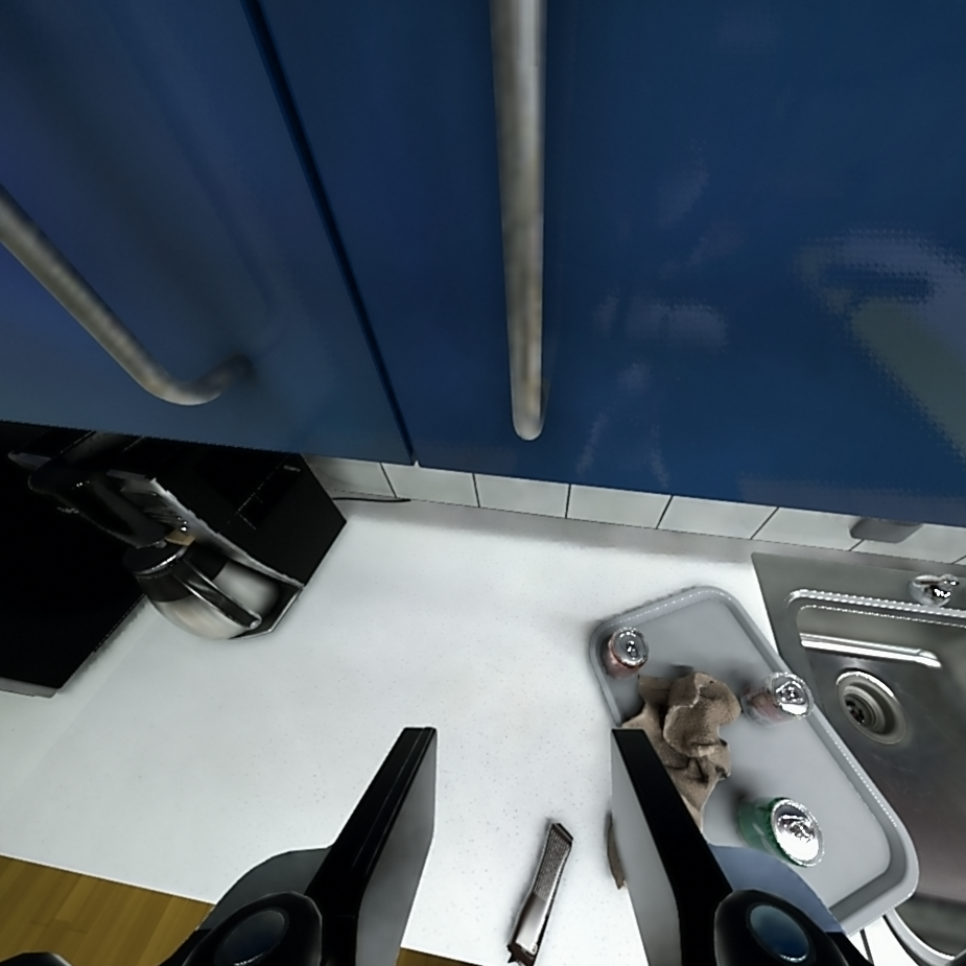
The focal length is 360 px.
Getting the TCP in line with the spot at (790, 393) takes 78mm right and 92mm up.
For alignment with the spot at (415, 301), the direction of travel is left.
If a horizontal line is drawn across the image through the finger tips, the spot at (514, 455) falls above it.
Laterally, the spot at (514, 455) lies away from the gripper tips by 6mm left.
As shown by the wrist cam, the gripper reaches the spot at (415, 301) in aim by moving up.
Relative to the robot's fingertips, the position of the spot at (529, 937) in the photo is lower.
